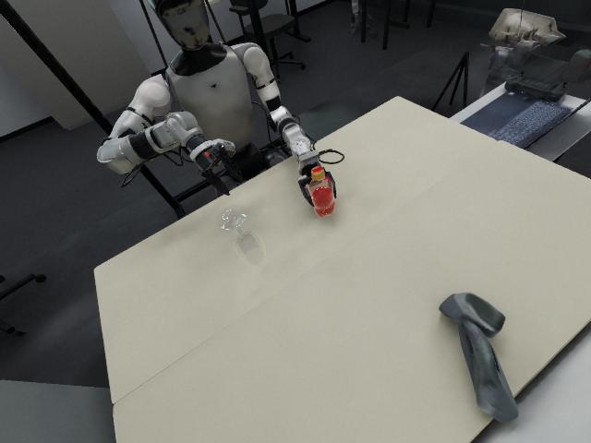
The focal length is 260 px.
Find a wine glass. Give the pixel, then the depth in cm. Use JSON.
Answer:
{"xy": [252, 248], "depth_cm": 60.8}

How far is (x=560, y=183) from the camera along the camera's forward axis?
25.73 inches

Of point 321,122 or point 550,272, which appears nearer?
point 550,272

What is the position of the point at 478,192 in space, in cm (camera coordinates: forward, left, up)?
(67.9, -48.6, 7.7)

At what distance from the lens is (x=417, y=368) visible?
0.477 m

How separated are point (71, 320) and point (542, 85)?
2.718m

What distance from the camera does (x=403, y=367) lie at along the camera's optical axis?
482mm

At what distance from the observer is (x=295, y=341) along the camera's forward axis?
0.541 meters

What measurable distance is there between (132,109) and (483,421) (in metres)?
0.955

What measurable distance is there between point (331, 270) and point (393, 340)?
0.195 m

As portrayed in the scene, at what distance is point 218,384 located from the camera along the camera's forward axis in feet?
1.705

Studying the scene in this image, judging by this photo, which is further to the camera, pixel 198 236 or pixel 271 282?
pixel 198 236

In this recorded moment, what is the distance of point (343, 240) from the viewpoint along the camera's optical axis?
0.665m

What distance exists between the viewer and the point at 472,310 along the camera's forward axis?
1.419 ft

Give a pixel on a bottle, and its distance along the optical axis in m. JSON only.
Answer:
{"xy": [319, 198], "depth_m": 0.627}

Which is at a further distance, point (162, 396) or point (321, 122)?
point (321, 122)

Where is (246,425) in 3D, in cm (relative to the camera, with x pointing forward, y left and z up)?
(47.2, 9.1, -37.6)

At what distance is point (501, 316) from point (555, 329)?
0.436ft

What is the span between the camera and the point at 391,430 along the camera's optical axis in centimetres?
43.3
